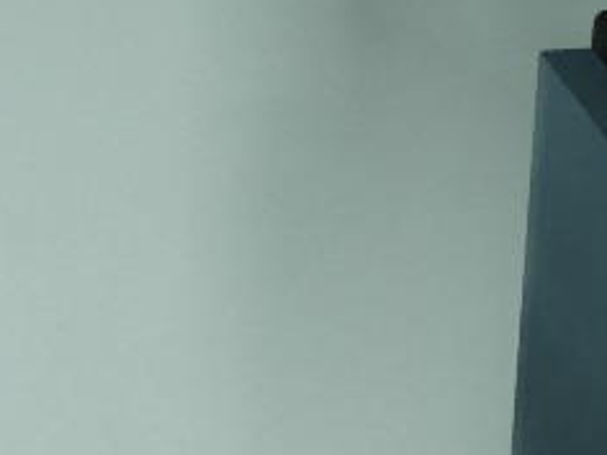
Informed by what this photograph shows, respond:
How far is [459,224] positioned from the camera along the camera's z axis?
139 millimetres

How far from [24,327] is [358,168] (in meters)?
0.057

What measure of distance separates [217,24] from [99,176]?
2.5cm

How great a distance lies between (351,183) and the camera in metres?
0.146

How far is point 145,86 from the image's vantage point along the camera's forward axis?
0.528 ft

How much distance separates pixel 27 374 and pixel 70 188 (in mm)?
26

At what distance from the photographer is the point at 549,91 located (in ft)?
0.205

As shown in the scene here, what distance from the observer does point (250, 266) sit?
157 millimetres

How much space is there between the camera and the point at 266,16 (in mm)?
148

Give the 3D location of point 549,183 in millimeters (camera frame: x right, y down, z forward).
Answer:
(9, -2, 63)

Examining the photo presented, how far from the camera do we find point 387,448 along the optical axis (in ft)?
0.493

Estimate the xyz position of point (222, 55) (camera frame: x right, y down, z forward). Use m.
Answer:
(-0.008, -0.016, 0.153)

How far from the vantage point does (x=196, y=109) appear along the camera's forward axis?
6.17 inches

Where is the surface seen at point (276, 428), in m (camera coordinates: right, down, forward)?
(-0.003, 0.020, 0.160)

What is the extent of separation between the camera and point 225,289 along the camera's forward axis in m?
0.160

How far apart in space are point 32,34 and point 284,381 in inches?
1.85
